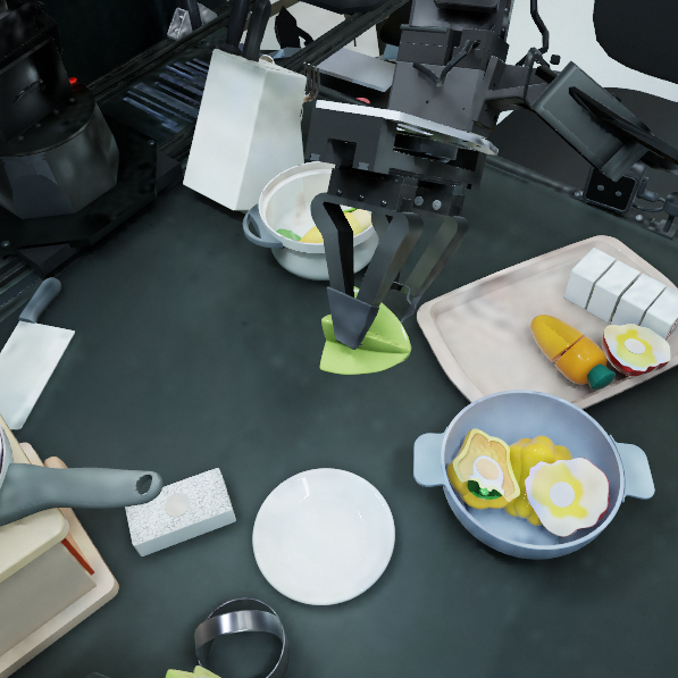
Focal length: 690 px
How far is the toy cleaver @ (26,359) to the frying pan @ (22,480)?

About 0.259 meters.

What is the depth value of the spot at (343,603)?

About 0.466 meters.

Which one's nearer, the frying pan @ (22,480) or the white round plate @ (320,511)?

The frying pan.

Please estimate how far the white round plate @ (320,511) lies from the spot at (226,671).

About 0.122 meters.

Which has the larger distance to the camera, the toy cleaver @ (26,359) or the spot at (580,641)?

The toy cleaver @ (26,359).

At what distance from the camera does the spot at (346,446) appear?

About 0.541 meters.

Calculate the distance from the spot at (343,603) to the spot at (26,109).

About 0.513 meters.

